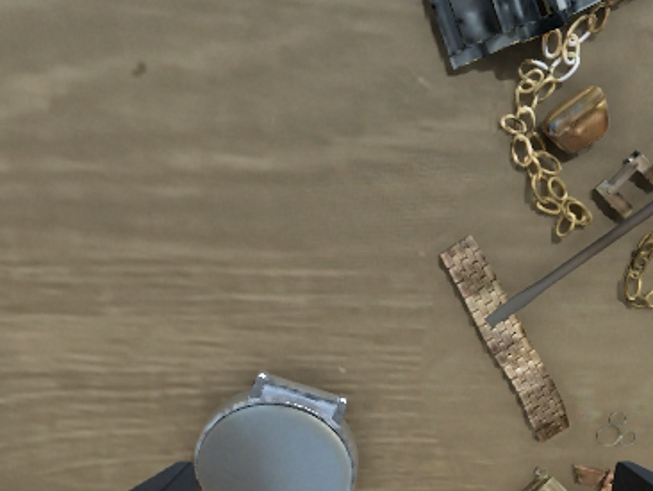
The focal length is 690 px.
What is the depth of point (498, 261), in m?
0.184
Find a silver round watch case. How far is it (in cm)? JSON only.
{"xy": [289, 470], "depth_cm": 19.8}
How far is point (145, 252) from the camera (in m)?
0.186
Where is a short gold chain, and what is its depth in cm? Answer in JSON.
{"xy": [548, 70], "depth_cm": 16.3}
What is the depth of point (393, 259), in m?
0.185
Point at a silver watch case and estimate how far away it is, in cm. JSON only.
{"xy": [259, 391], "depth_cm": 19.2}
